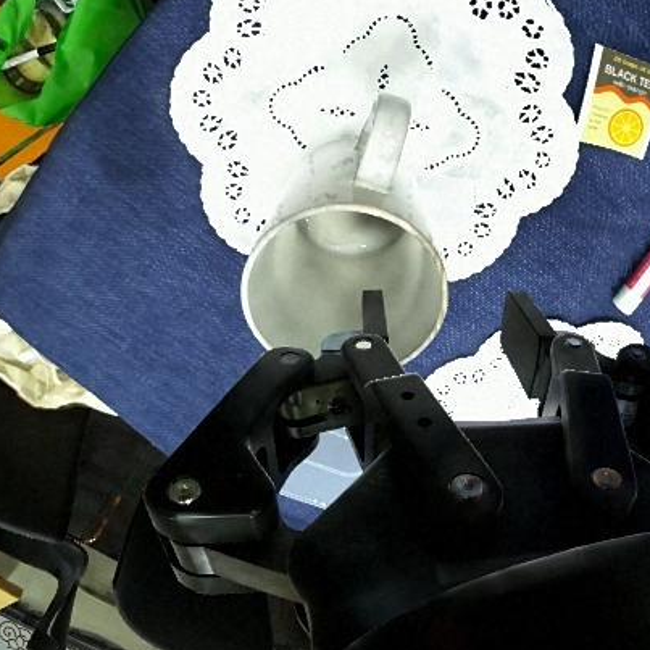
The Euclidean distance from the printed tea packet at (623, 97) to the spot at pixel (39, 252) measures 17 inches.
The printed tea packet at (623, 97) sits 9 inches from the camera.
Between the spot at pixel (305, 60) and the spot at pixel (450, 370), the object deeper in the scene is the spot at pixel (450, 370).
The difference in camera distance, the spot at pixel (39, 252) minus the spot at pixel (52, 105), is -16 inches.
